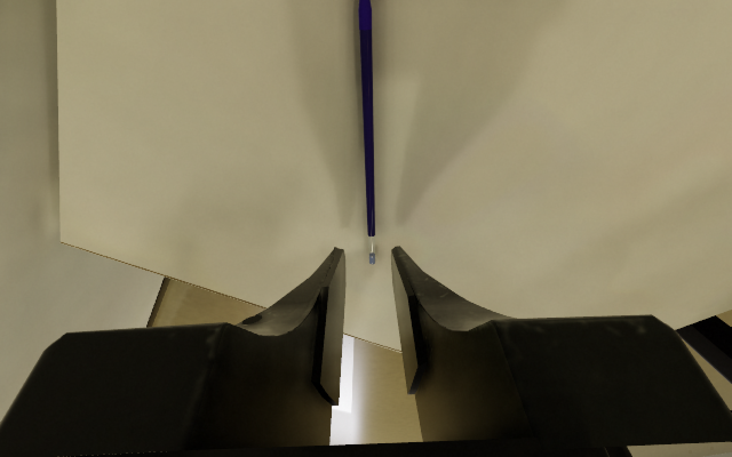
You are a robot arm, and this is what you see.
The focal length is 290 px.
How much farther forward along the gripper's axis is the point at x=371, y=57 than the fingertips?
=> Counting only the direction the gripper points, the point at x=371, y=57 is ahead of the jaw tips by 2.4 cm.
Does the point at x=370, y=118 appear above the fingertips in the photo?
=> Yes.
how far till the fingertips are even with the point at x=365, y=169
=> In the gripper's forward direction, the gap from the tips to the point at x=365, y=169 measures 1.7 cm.
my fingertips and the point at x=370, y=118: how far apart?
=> Straight-line range from the fingertips to the point at x=370, y=118: 6.0 cm.
